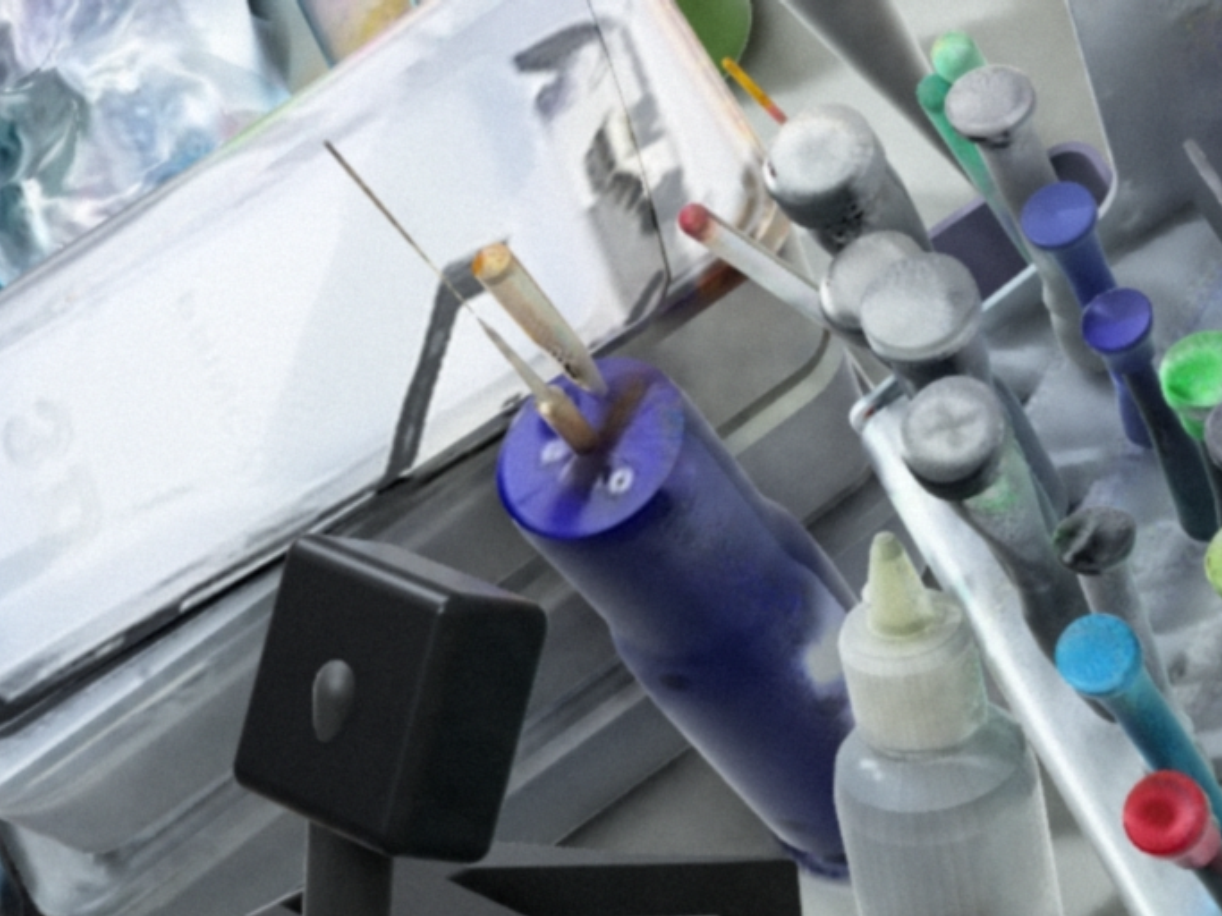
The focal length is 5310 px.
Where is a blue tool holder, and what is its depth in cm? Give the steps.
Position in the image: (596, 503)
Edges: (595, 608), (749, 479)
Size in the image = √((749 - 595)² + (608 - 479)²) = 201 px
Actual size ≈ 3.5 cm
Distance = focal length × actual size / size in the image = 5310 × 3.5 / 201 = 92.5 cm
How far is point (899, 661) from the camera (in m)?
0.89
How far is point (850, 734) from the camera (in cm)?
91.2
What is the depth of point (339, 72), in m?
0.98
